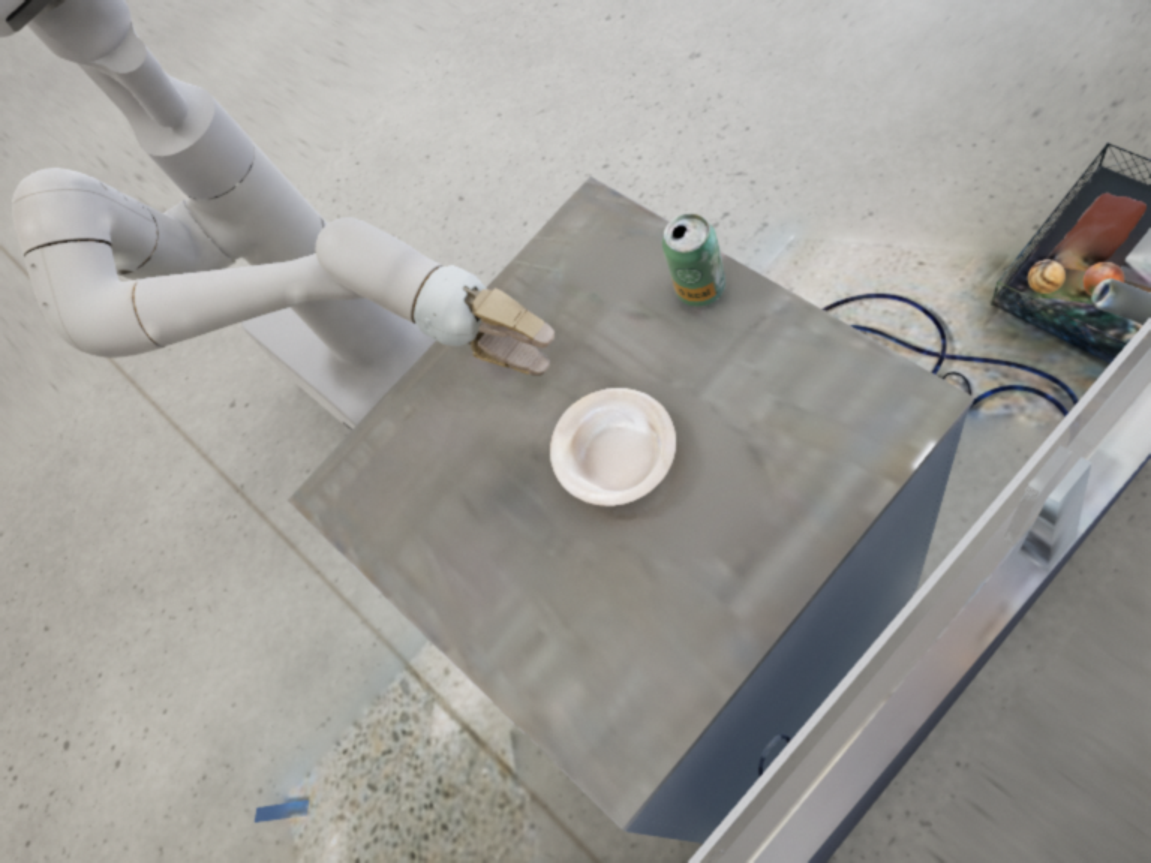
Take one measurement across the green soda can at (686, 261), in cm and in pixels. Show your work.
Actual size ≈ 6.4 cm
Edge pixels: (668, 266), (720, 253)
Apparent size = √((720 − 668)² + (266 − 253)²) = 54 px
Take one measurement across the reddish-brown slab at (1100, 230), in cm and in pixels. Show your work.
Actual size ≈ 20.4 cm
Edge pixels: (1070, 268), (1128, 197)
Apparent size = √((1128 − 1070)² + (268 − 197)²) = 92 px
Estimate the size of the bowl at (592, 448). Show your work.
Actual size ≈ 15.2 cm
Edge pixels: (550, 447), (675, 447)
Apparent size = 675 − 550 = 125 px
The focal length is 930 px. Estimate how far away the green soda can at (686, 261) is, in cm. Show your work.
Distance from the camera = focal length × actual size / apparent size = 930 × 6.4 / 54 = 110.2 cm
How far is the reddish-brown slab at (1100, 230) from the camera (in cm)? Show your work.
Distance from the camera = focal length × actual size / apparent size = 930 × 20.4 / 92 = 206.2 cm
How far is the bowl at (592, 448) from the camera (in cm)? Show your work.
Distance from the camera = focal length × actual size / apparent size = 930 × 15.2 / 125 = 113.1 cm
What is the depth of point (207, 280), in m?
1.161
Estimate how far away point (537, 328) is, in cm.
109.9
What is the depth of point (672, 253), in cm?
110.1
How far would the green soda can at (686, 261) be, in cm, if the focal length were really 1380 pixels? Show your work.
Distance from the camera = focal length × actual size / apparent size = 1380 × 6.4 / 54 = 163.6 cm
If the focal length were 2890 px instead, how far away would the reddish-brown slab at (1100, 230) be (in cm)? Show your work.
Distance from the camera = focal length × actual size / apparent size = 2890 × 20.4 / 92 = 640.8 cm
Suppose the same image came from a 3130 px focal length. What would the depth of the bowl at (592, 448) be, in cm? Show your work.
Distance from the camera = focal length × actual size / apparent size = 3130 × 15.2 / 125 = 380.6 cm
